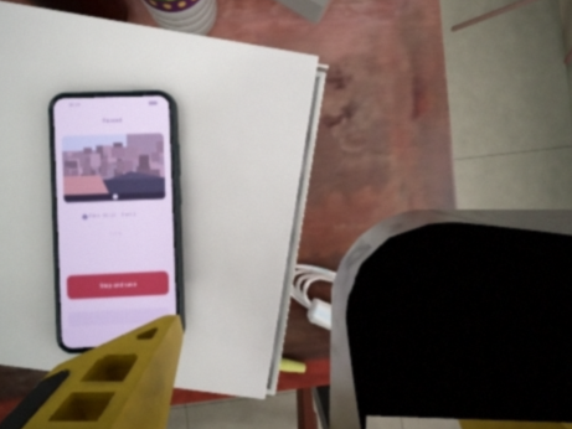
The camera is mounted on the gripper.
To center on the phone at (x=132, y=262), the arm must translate left.
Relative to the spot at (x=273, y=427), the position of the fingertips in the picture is higher.
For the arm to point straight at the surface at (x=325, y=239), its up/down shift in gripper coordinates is 11 centimeters down.
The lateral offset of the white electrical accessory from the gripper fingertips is 4 centimeters right.
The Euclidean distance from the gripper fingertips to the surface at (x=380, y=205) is 24 centimeters.
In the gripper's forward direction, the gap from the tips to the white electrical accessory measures 12 centimeters.
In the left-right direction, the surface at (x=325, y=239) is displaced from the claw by 5 centimeters right.
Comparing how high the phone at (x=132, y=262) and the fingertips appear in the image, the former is higher.
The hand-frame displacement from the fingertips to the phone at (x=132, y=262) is 10 centimeters left, 3 centimeters down and 6 centimeters forward.
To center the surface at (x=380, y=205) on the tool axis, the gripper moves 11 centimeters right and 8 centimeters down.
